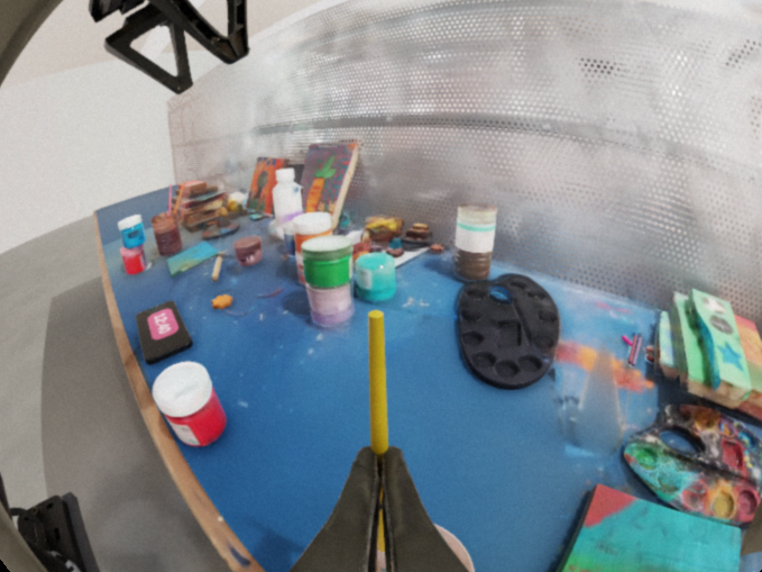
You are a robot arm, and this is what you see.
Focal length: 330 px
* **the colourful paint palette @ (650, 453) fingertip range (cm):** 29.2
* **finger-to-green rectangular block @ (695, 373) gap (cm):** 36.4
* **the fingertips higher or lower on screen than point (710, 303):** lower
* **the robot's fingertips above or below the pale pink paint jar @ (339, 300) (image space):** below
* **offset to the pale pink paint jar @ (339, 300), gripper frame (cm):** left by 5.2; down by 10.5; forward by 31.3
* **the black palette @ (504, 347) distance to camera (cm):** 35.9
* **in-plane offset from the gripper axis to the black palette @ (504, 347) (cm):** right by 14.3; down by 13.1
